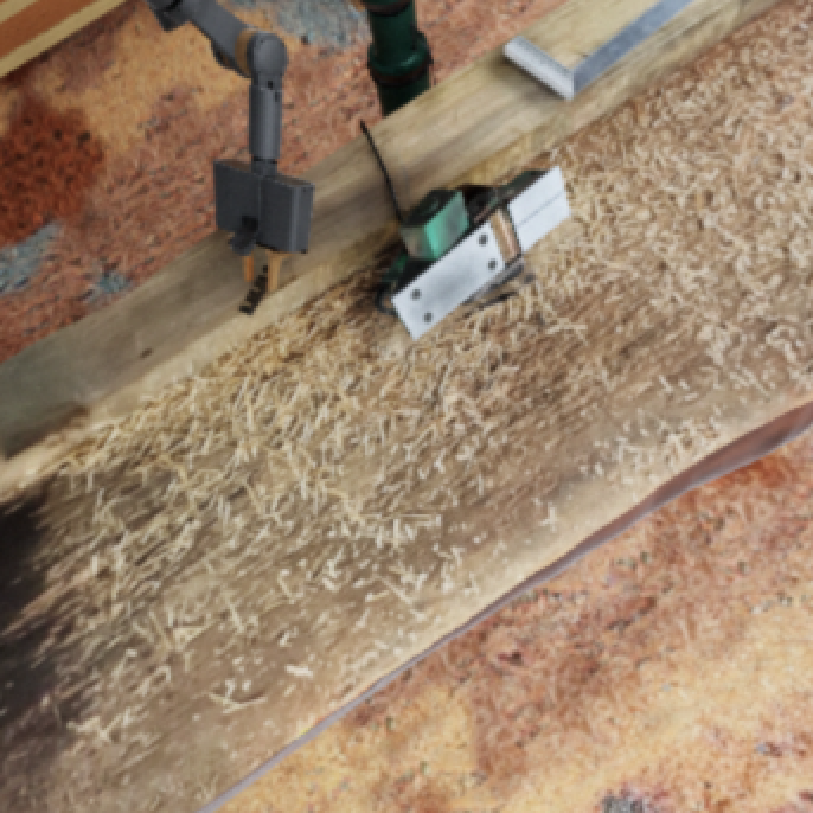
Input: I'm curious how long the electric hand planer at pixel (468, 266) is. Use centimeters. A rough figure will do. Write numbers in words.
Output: Thirty-one centimetres.
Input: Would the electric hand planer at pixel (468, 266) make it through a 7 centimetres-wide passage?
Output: No.
